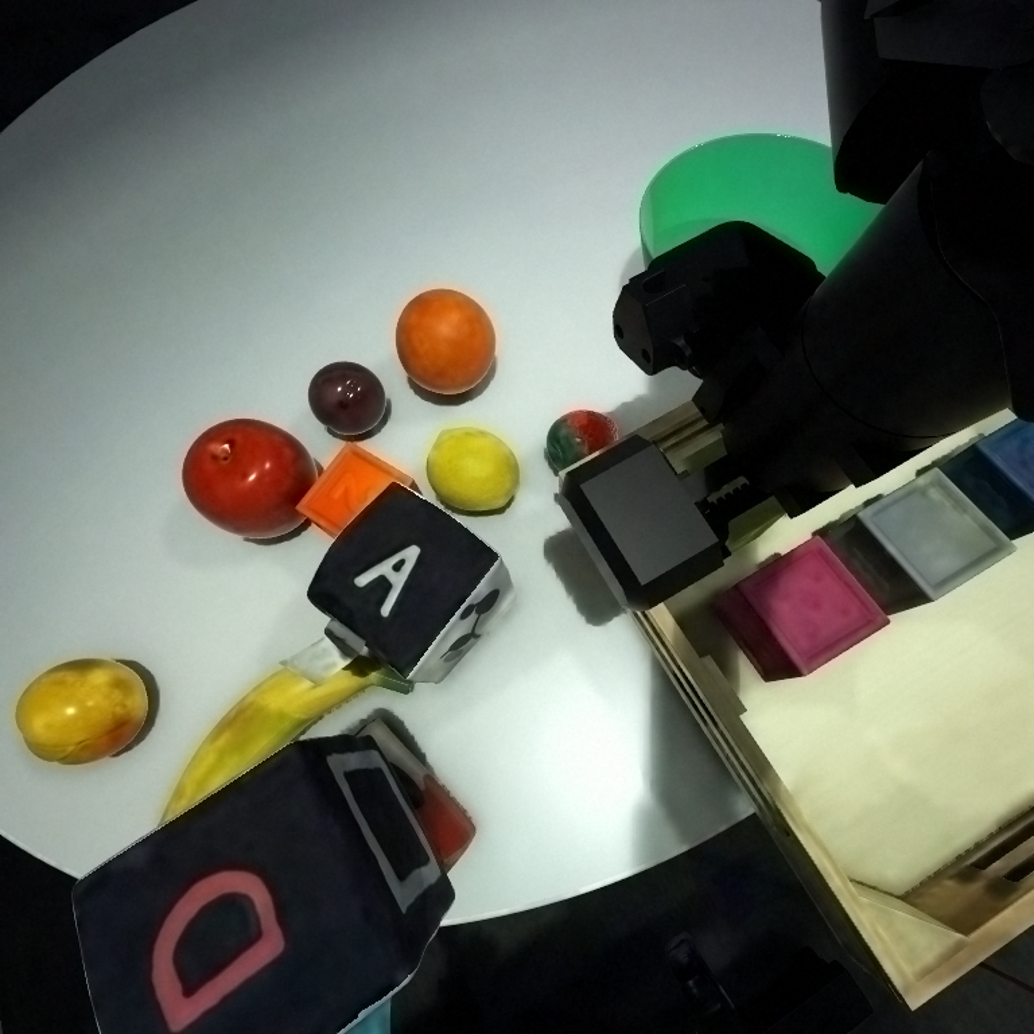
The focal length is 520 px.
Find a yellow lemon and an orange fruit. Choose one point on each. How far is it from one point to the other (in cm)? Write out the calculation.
Yellow lemon: pixel (482, 469), depth ≈ 32.2 cm
Orange fruit: pixel (446, 321), depth ≈ 33.8 cm
Offset across the image ≈ 10.0 cm
Depth offset = 33.8 - 32.2 = 1.6 cm
Straight-line distance = √(offset across the image² + depth offset²) = √(10.0² + 1.6²) = 10.1 cm
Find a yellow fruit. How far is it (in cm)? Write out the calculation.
Location: (84, 715)
Edge pixels: (59, 663), (106, 757)
Apparent span = √((106 - 59)² + (757 - 663)²) = 105 px
Actual span ≈ 6.1 cm
Depth = focal length · actual span / apparent span = 520 · 6.1 / 105 = 30.2 cm
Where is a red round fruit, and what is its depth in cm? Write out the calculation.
Location: (264, 481)
Edge pixels: (232, 534), (264, 421)
Apparent span = √((264 - 232)² + (534 - 421)²) = 117 px
Actual span ≈ 7.4 cm
Depth = focal length · actual span / apparent span = 520 · 7.4 / 117 = 32.9 cm
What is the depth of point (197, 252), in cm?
48.1
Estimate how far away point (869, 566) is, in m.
0.29
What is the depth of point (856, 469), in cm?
15.5
